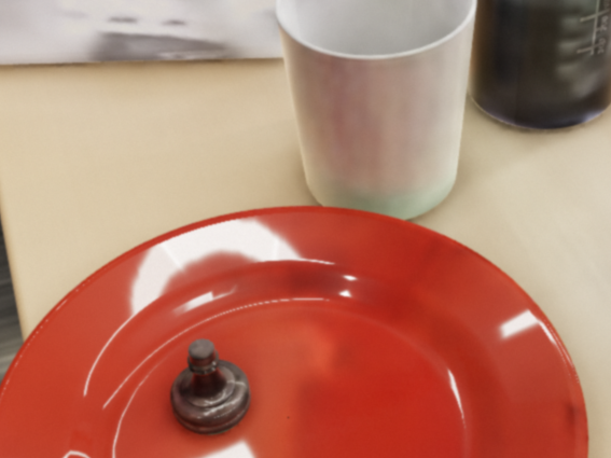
1. How much is the distance from the spot at pixel (411,403) to the spot at pixel (477,64)?
A: 44 in
B: 9 in
C: 15 in
D: 26 in
B
2. Does the spot at pixel (21,222) lie beyond 12 in of the camera?
A: Yes
B: No
A
3. If you measured straight from the dark water bottle at (541,2) to the white cup at (400,160) with a ruler, what would you get?
A: 5 in
B: 8 in
A
4. Guess how far the dark water bottle at (541,2) is from the lens.
A: 14 in
B: 8 in
C: 5 in
D: 25 in
D
